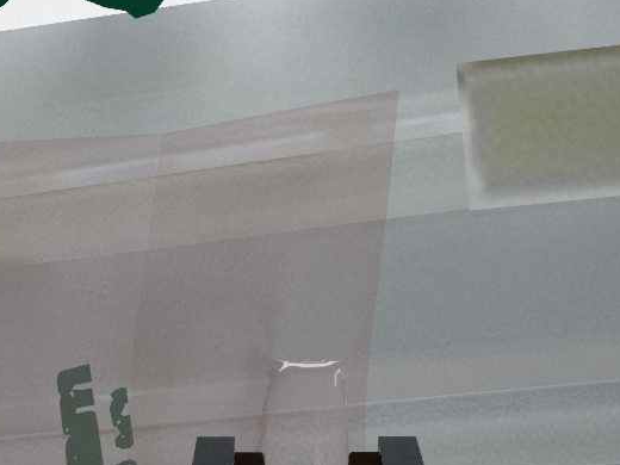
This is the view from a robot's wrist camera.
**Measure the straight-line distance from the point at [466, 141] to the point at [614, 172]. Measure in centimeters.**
2.6 cm

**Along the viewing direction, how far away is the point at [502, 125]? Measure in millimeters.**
186 mm

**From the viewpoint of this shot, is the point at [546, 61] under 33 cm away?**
Yes

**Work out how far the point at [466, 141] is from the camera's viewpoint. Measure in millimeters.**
186 mm

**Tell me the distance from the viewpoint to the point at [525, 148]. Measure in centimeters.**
18.4 cm

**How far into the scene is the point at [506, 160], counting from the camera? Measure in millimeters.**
184 mm

